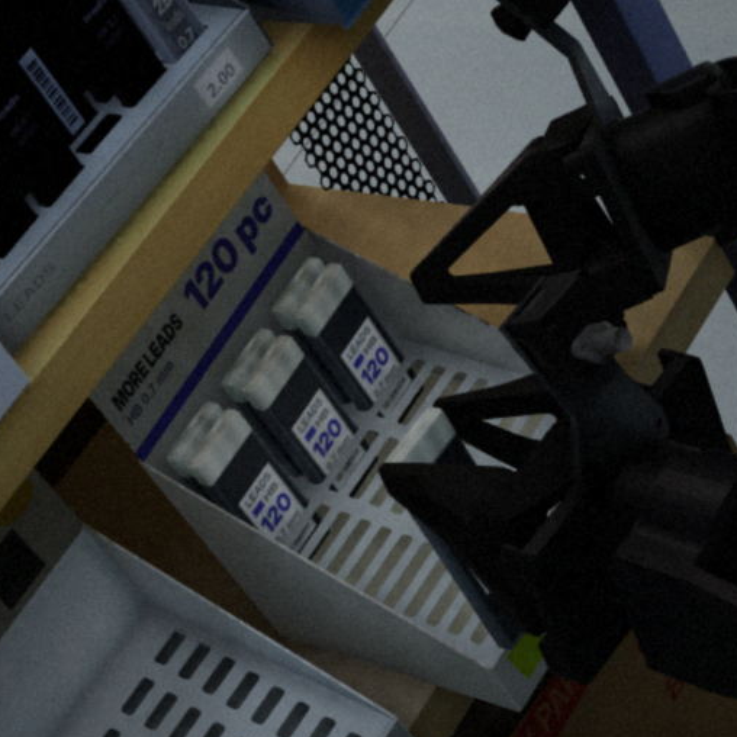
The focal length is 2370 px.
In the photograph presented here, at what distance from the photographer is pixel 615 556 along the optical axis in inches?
29.32

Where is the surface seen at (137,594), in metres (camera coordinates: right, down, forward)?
(-0.099, 0.097, 1.016)

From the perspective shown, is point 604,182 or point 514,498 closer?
point 514,498

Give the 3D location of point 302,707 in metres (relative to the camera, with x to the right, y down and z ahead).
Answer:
(-0.027, 0.141, 0.986)

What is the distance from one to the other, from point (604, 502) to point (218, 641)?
0.279 m

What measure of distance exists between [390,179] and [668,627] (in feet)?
3.636

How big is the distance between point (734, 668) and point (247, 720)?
285 millimetres

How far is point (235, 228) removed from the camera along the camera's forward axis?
99.8cm

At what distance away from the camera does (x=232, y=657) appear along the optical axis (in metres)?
0.991

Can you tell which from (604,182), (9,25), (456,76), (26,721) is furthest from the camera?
(456,76)

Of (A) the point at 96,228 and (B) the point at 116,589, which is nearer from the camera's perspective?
(A) the point at 96,228

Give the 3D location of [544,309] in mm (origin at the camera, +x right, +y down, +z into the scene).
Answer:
(54, -18, 722)

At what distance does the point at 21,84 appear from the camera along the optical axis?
81.6 cm

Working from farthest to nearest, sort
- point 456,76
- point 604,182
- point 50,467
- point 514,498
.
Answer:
point 456,76, point 50,467, point 604,182, point 514,498

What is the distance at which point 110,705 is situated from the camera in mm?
996

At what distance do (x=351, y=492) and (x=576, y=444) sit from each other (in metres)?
0.298

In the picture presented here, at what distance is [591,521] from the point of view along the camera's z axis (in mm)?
764

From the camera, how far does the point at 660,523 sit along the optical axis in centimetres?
74.6

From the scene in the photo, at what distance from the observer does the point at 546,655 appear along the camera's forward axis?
78.7 centimetres

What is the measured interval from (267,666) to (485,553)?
18.7 centimetres

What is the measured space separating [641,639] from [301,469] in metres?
0.284

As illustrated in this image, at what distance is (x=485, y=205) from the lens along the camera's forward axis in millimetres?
959
